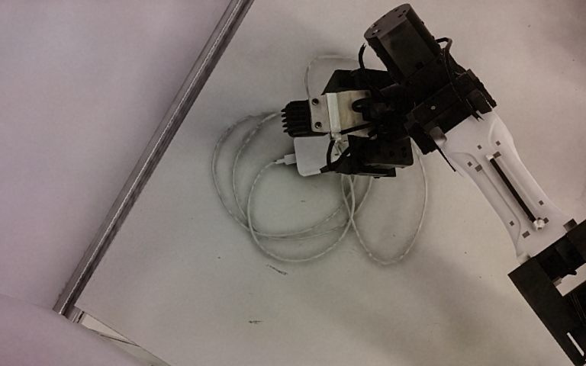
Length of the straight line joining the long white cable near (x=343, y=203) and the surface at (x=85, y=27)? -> 0.38 meters
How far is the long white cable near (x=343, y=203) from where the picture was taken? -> 2.20 meters
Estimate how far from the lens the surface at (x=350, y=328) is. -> 2.17 meters
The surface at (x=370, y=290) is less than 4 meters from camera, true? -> Yes
